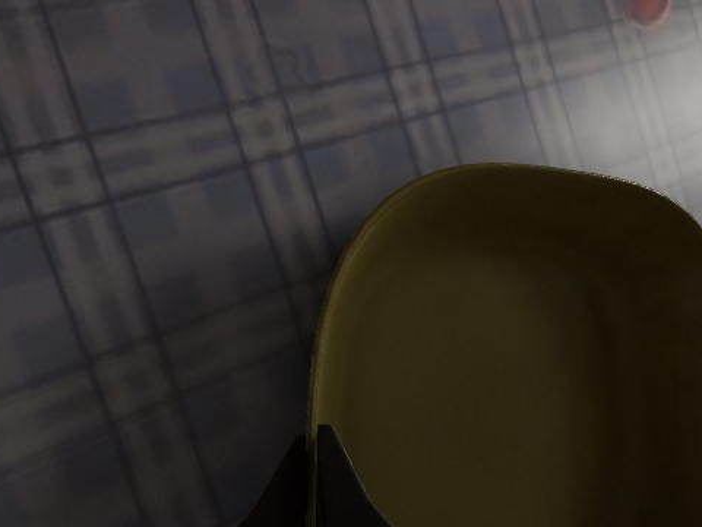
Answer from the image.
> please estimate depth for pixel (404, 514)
roughly 5.4 inches
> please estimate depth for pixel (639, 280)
roughly 6.7 inches
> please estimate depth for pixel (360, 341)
roughly 5.2 inches
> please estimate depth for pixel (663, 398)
roughly 6.8 inches
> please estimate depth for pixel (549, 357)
roughly 6.4 inches
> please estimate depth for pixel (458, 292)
roughly 5.8 inches
